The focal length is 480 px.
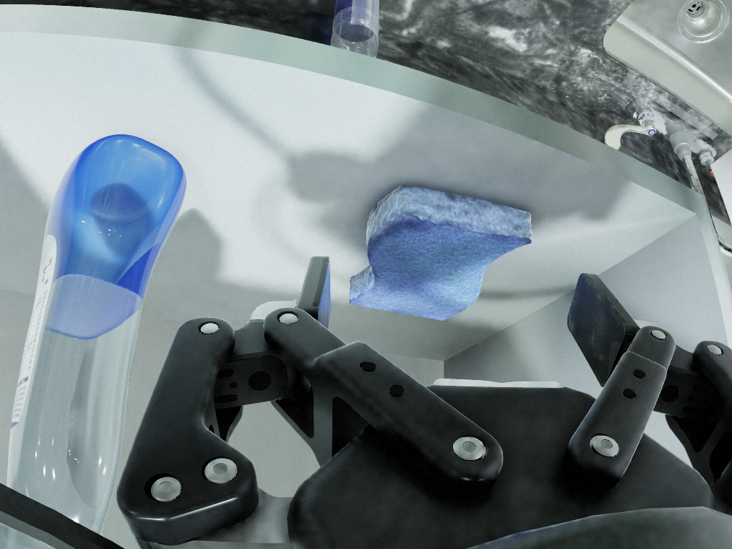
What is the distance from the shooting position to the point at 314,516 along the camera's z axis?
0.07m

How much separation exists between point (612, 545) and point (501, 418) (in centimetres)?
5.3

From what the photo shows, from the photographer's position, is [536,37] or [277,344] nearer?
[277,344]

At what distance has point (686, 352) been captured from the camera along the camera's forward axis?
117 millimetres

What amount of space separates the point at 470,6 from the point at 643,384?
2.177 ft

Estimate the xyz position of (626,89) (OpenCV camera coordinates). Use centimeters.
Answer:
(45.3, -32.1, 70.6)

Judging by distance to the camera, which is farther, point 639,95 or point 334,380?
point 639,95

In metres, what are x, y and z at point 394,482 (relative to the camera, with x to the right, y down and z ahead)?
(0.005, 0.034, 0.074)

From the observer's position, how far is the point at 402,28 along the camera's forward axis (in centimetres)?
65.0

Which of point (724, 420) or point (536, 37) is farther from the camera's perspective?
point (536, 37)

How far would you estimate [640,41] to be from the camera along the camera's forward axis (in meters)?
0.74

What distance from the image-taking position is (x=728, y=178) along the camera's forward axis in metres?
0.20

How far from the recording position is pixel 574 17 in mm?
597

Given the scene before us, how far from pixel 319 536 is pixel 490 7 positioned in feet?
2.33

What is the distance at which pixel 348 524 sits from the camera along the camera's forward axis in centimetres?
6.6

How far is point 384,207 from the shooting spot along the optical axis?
22.6 cm

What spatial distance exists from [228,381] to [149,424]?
32 millimetres
